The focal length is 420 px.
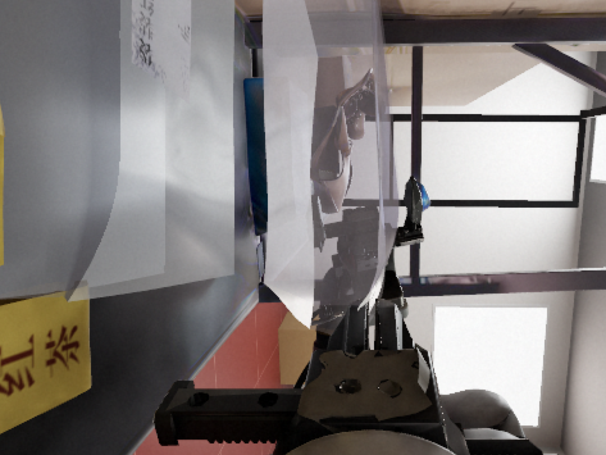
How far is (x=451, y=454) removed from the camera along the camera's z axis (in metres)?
0.09

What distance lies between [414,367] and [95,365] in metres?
0.25

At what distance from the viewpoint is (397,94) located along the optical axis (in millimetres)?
1908

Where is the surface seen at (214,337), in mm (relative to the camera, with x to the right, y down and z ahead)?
(-93, 123, 487)

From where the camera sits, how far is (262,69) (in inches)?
26.10

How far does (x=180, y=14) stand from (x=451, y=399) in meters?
0.41

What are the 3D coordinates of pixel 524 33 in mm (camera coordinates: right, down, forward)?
(293, -256, 508)

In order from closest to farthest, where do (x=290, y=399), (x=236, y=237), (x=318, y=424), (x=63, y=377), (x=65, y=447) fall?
(x=318, y=424) < (x=290, y=399) < (x=63, y=377) < (x=65, y=447) < (x=236, y=237)

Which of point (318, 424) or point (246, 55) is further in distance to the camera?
point (246, 55)

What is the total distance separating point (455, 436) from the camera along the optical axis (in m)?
0.10

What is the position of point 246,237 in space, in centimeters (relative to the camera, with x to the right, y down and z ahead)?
(-7.1, 1.5, 59.5)

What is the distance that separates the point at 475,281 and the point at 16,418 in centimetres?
53.7

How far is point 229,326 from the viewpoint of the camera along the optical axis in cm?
53.4

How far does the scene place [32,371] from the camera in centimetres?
22.2

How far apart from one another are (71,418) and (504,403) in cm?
36.2

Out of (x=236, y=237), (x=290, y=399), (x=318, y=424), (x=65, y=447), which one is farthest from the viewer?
(x=236, y=237)

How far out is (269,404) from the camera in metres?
0.13

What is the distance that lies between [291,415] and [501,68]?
1460 mm

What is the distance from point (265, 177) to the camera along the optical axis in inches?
23.21

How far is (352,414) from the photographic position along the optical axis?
99 mm

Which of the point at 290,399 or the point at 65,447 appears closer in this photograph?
the point at 290,399

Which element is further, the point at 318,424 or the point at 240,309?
the point at 240,309

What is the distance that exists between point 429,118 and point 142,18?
1.57m
